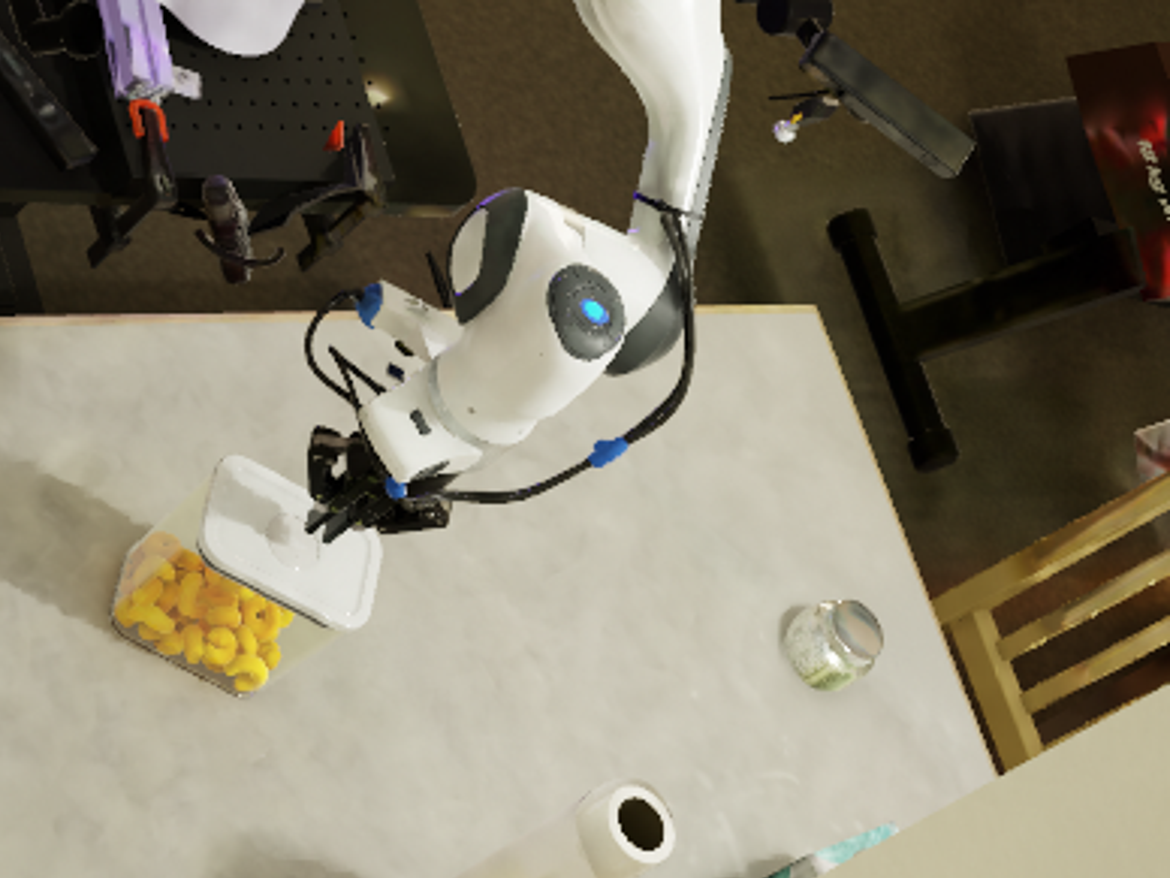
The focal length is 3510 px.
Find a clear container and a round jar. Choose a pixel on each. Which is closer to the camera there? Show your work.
Clear container: at (242, 635), depth ≈ 281.8 cm
Round jar: at (800, 647), depth ≈ 325.3 cm
Comparison: 281.8 < 325.3
Closer: clear container
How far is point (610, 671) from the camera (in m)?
3.144
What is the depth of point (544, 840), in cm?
269.0
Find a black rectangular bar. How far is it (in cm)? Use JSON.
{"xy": [13, 82], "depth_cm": 306.7}
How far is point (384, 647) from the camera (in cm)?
301.1
